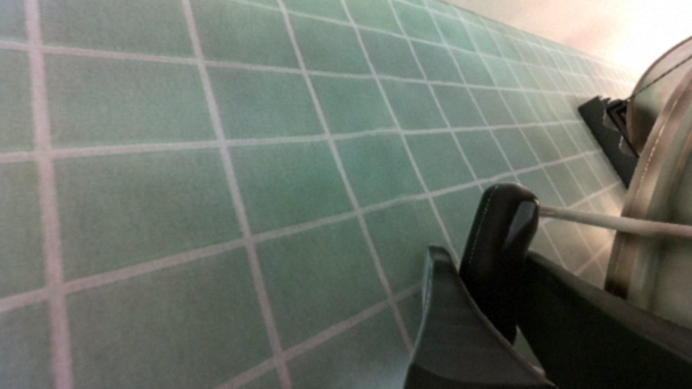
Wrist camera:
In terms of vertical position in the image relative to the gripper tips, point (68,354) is further down.
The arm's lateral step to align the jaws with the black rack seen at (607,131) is 9.0 inches to the right.
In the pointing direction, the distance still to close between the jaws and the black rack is 9.0 inches.
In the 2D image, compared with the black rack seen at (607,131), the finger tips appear lower.
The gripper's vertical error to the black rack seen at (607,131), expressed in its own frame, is 0.6 inches up.
